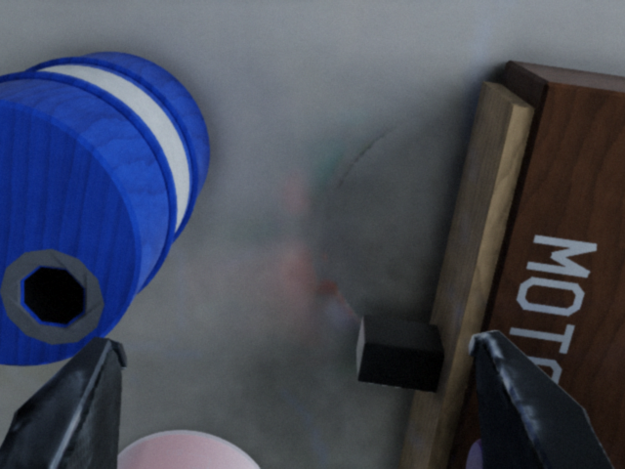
The surface at column 48, row 319 is at a depth of 162 mm.
In this photo, of the surface at column 45, row 128 and the surface at column 617, row 381, the one closer to the camera is the surface at column 45, row 128.
The distance from the surface at column 617, row 381 to the surface at column 48, row 319 is 151 mm.
The camera sees the surface at column 330, row 455 at a depth of 273 mm.
The z-distance from the camera to the surface at column 492, row 237 is 195 mm.
The direct distance between the surface at column 265, row 23 and the surface at column 603, row 386 works out to 143 mm.
